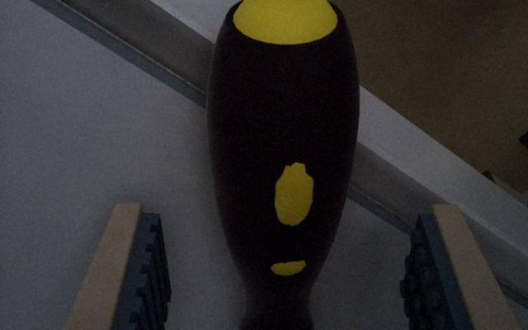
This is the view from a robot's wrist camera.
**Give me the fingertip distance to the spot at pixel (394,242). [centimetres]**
About 3.5 centimeters.

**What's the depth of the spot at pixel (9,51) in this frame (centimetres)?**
About 9.5 centimeters.

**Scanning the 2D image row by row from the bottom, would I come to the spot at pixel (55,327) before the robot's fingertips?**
Yes.

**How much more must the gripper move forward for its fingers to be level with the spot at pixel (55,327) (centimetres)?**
About 1.9 centimeters.

